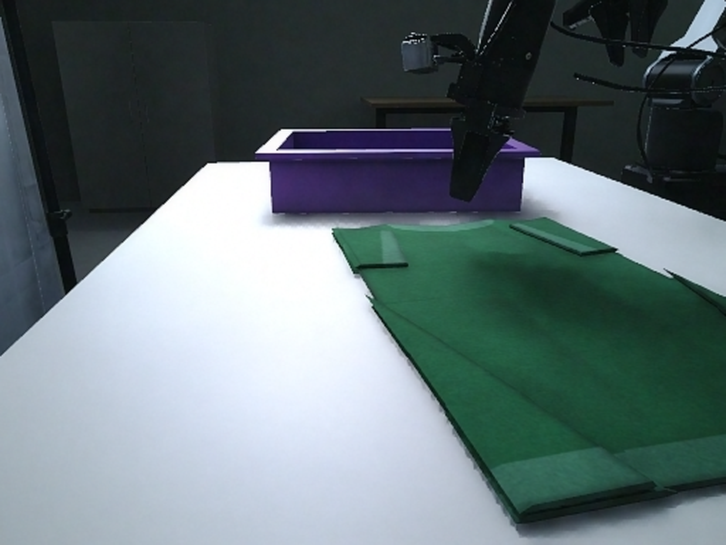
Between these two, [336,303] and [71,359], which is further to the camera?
[336,303]

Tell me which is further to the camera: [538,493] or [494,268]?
[494,268]

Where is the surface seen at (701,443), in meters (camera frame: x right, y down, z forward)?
(0.163, 0.082, 0.280)

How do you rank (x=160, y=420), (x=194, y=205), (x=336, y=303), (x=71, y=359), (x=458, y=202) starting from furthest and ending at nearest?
(x=194, y=205) → (x=458, y=202) → (x=336, y=303) → (x=71, y=359) → (x=160, y=420)

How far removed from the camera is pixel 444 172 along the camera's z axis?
0.733 metres

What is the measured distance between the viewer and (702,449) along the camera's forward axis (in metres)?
0.276

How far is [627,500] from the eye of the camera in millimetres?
245

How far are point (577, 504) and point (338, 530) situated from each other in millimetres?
100

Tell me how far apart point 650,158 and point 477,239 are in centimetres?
42.5

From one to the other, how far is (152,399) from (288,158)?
0.435 metres

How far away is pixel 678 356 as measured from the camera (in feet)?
1.195

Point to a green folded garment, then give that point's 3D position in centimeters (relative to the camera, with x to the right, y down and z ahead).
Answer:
[640,389], at (15.6, 6.6, 32.8)

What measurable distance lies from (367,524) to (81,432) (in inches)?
6.31

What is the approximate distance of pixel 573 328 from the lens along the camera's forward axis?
0.404 m

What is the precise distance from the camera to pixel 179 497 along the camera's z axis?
0.254m

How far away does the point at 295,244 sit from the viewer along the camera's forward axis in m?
0.616

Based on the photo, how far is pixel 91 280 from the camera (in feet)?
1.687

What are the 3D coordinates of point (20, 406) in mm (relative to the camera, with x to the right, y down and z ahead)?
(-189, 74, 322)
